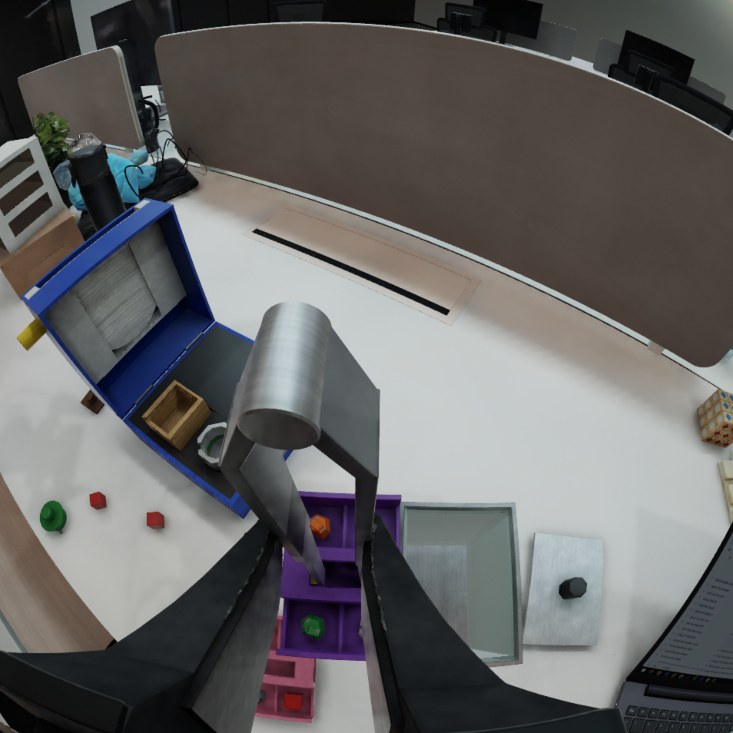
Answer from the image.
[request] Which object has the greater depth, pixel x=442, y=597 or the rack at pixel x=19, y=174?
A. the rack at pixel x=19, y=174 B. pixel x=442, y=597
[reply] A.
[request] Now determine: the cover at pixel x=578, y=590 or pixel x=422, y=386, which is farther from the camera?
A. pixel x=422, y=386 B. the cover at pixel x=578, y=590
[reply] A.
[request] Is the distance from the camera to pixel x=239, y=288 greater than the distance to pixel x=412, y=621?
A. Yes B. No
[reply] A.
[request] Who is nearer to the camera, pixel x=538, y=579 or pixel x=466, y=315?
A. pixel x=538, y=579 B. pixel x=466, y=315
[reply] A.
